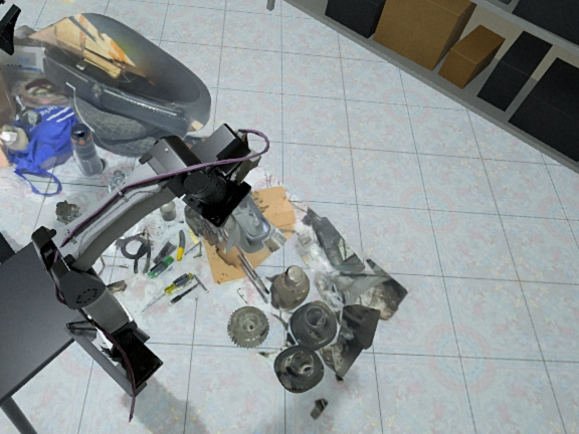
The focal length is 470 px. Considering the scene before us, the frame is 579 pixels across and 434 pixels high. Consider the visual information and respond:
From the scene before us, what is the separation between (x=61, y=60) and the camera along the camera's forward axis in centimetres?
165.1

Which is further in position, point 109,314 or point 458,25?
point 458,25

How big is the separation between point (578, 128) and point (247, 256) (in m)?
1.408

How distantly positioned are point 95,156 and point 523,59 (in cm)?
177.2

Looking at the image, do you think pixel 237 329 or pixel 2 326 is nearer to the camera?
pixel 2 326

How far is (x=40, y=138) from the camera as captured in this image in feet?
5.529

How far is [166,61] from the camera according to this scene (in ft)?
5.663

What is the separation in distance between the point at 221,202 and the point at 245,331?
0.712 m

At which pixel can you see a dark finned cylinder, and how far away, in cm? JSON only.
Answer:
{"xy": [312, 319], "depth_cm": 150.4}

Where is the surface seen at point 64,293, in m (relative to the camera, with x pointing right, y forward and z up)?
(-0.334, 0.682, -0.114)

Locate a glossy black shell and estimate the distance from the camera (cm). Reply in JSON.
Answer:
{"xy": [177, 109], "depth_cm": 164.1}

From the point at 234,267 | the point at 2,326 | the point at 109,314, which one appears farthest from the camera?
the point at 234,267

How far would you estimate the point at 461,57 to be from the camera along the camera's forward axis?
6.836 ft

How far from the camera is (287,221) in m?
1.778

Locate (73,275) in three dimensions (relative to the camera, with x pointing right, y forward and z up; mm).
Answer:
(-312, 664, -85)

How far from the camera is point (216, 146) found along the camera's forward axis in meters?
0.748

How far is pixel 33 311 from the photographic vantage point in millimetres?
1170

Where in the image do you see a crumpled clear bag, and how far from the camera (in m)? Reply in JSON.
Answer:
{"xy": [330, 293], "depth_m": 1.619}

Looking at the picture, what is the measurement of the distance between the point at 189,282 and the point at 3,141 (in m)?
0.851

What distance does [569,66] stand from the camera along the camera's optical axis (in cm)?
210.4
